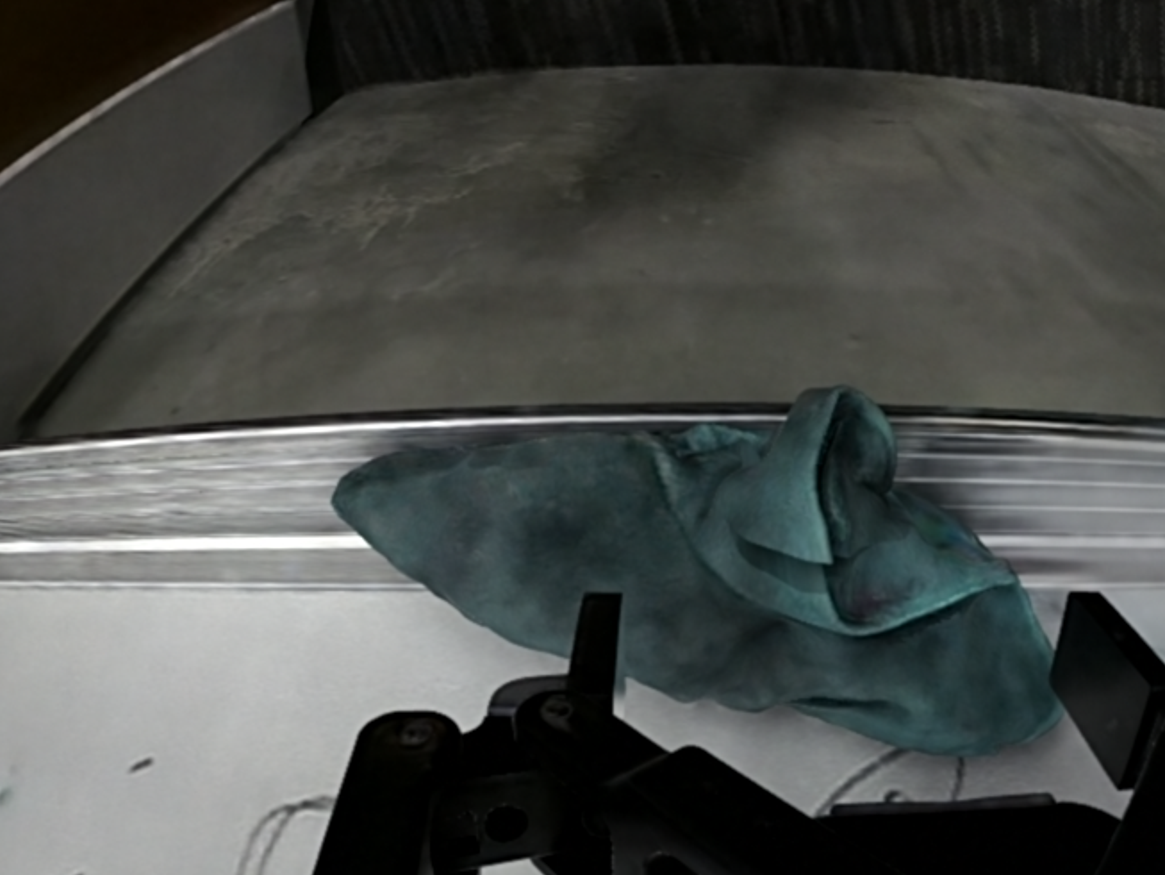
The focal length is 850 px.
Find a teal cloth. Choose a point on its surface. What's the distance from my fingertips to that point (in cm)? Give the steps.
Where the fingertips would meet: at (839, 612), depth: about 17.0 cm
Teal cloth: at (866, 624), depth: about 23.9 cm
Forward = object depth - fingertip depth = 23.9 - 17.0 = 6.9 cm
Right of the fingertips: about 2.5 cm
Down from the fingertips: about 0.7 cm
Distance = sqrt(forward^2 + right^2 + down^2) = sqrt(6.9^2 + 2.5^2 + 0.7^2) = 7.4 cm
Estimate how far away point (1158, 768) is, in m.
0.09
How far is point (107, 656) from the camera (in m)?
0.31
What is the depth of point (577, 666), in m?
0.13
